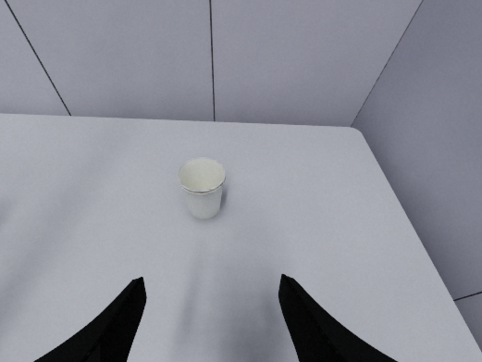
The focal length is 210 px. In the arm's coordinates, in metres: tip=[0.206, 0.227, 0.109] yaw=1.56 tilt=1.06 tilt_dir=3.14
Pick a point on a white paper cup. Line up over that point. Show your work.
White paper cup: at (195, 183)
Spot straight below the gripper: (215, 325)
Gap right in the image ≈ -0.034 m
Gap up in the image ≈ 0.214 m
Image right, in the arm's axes = (cos(yaw), sin(yaw)) = (cos(1.56), sin(1.56)) = (0.011, 1.000)
Image up, in the arm's axes = (-sin(yaw), cos(yaw)) = (-1.000, 0.011)
Move = gap right × image right + gap up × image up = -0.034 × (0.011, 1.000) + 0.214 × (-1.000, 0.011) = (-0.214, -0.032) m
Target = tip + move = (0.206, 0.227) + (-0.214, -0.032) = (-0.008, 0.195) m
Length of the move = √((-0.214)² + (-0.032)²) = 0.216 m
Already lined up (within 0.02 m)? 0.216 ≥ 0.02, so no
